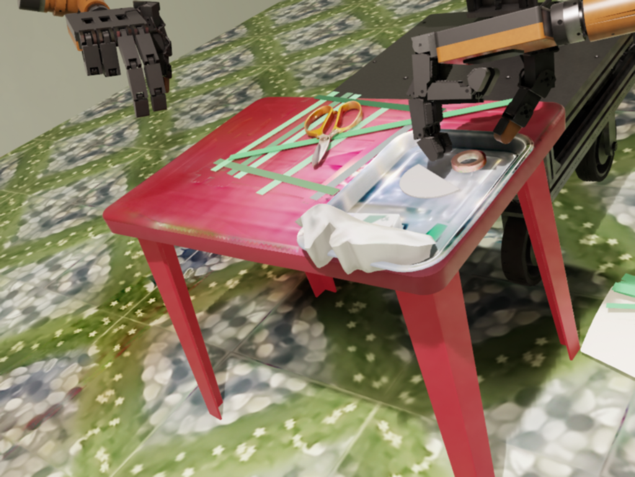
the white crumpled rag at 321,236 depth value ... 30.2 in.
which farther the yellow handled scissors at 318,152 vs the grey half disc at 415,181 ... The yellow handled scissors.
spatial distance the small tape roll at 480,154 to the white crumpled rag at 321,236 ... 10.5 in.
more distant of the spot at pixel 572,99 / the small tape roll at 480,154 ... The spot at pixel 572,99.
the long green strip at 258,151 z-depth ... 44.1 in.
